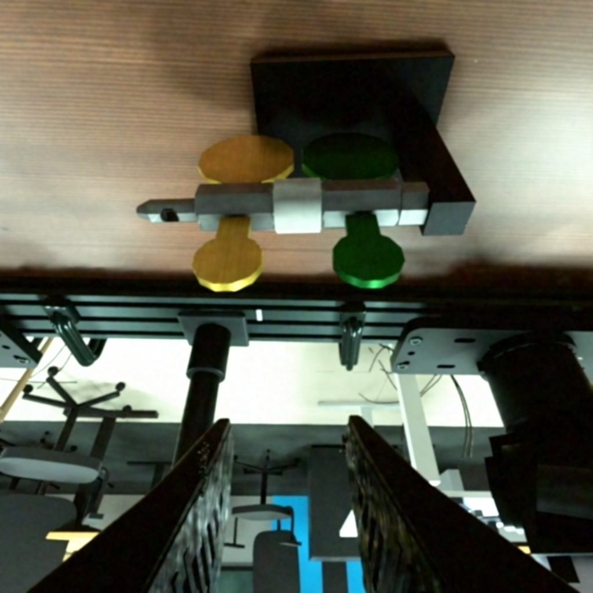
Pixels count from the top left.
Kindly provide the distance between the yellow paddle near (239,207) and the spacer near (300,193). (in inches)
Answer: Roughly 0.9 inches
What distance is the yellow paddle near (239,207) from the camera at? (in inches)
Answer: Roughly 5.2 inches
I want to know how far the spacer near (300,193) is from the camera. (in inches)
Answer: Roughly 5.2 inches
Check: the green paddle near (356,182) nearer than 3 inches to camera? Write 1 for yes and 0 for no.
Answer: 0
